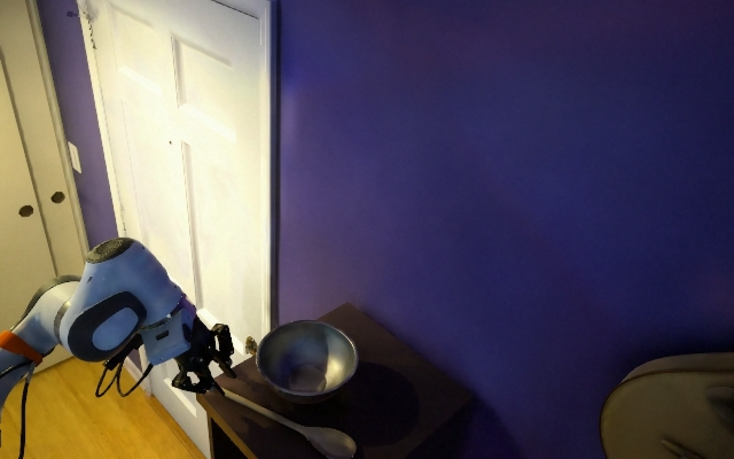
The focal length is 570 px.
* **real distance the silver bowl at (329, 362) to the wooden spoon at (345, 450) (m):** 0.20
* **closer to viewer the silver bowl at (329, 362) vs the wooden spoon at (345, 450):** wooden spoon
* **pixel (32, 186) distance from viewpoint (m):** 2.49
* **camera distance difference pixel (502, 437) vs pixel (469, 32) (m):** 0.26
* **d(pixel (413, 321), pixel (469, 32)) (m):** 0.61
